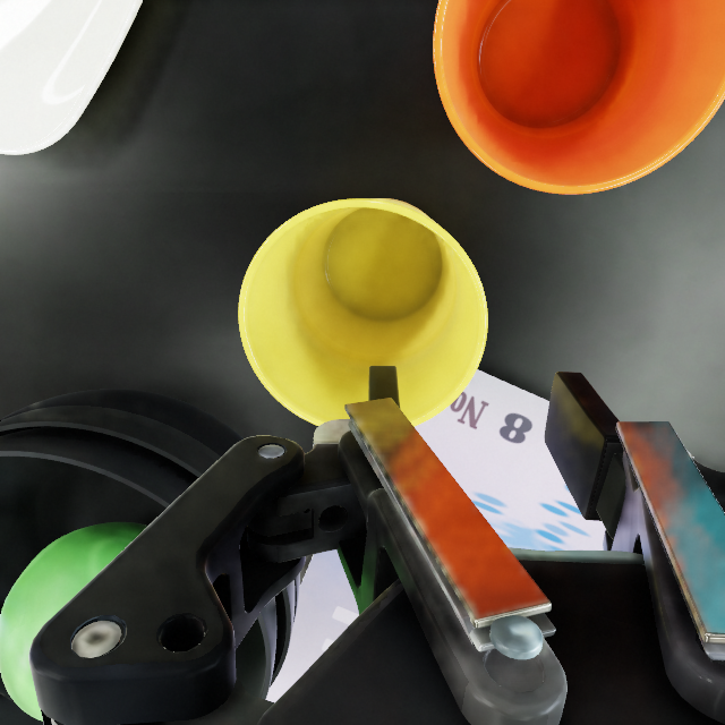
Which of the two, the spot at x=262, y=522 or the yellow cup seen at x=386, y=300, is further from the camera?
The yellow cup seen at x=386, y=300 is further.
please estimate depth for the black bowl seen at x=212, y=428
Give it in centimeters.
Its depth is about 26.6 centimetres.
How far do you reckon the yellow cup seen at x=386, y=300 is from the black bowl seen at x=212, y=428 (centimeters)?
Around 9.2 centimetres, point to point.
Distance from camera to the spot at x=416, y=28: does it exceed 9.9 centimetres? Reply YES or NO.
YES
